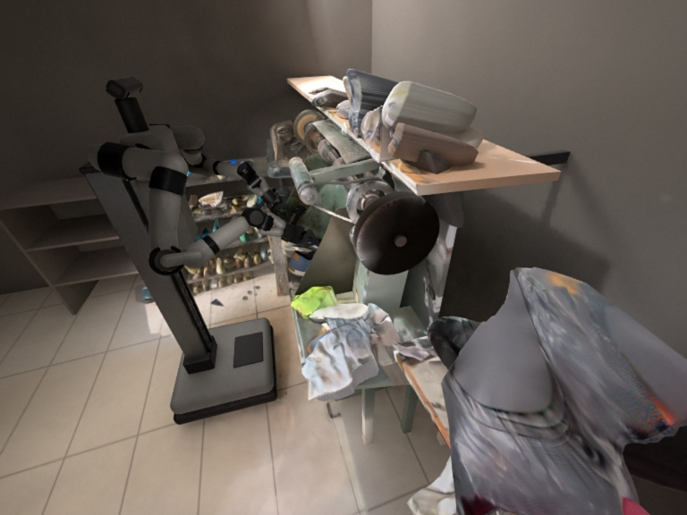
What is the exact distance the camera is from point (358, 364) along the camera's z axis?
0.867m

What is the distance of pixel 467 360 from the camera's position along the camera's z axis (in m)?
0.643

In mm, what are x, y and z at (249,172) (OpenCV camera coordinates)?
(-401, -363, 1264)

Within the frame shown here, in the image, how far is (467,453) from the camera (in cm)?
57.7

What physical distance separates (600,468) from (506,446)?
0.130m

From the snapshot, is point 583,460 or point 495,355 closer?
point 583,460

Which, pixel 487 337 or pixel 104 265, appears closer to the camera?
pixel 487 337

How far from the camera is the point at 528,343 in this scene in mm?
549

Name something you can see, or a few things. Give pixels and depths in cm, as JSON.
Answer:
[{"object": "green cloth rag", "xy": [306, 308], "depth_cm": 103.8}, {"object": "dark round pulley", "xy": [382, 260], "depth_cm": 66.6}]

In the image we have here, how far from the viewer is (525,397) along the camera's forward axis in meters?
0.543

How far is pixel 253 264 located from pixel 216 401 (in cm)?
108.4

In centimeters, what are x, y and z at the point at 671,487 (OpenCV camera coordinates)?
(63.0, 44.3, 57.2)

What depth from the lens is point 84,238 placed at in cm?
187.4

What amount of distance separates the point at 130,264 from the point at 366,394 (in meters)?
1.944

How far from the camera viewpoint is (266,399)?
1.469m

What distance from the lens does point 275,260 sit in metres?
2.131

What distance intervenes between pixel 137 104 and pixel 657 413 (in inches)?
52.25

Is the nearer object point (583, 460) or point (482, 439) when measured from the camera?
point (583, 460)
